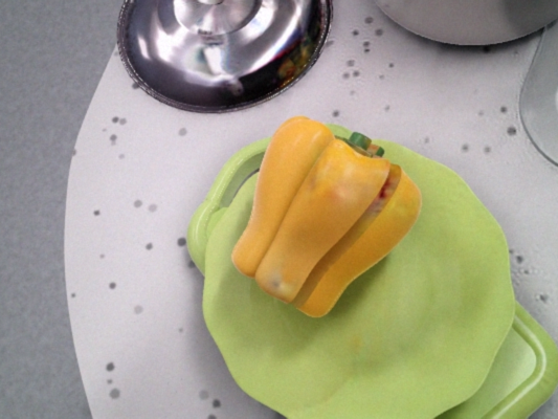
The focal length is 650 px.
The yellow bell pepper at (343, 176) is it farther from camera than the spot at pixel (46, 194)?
Nope.
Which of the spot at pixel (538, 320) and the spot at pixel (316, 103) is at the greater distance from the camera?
spot at pixel (316, 103)
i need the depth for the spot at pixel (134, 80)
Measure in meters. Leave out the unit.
0.264
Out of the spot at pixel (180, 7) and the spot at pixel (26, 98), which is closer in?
spot at pixel (180, 7)
